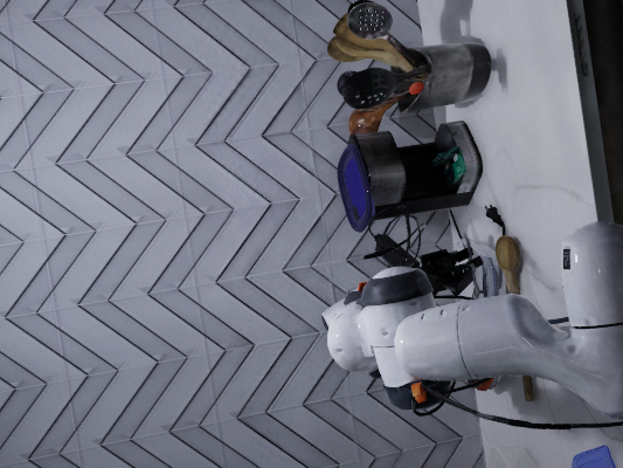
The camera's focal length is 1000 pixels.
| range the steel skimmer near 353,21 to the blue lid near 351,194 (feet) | 1.3 |
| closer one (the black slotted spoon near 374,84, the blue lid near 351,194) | black slotted spoon |
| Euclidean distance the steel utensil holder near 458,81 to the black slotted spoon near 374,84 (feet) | 0.8 |
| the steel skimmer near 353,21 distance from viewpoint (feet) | 6.3 |
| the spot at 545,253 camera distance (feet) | 6.1 |
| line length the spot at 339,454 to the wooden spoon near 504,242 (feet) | 2.0 |
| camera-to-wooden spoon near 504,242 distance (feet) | 6.6 |
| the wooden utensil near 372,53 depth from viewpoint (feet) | 6.6 |
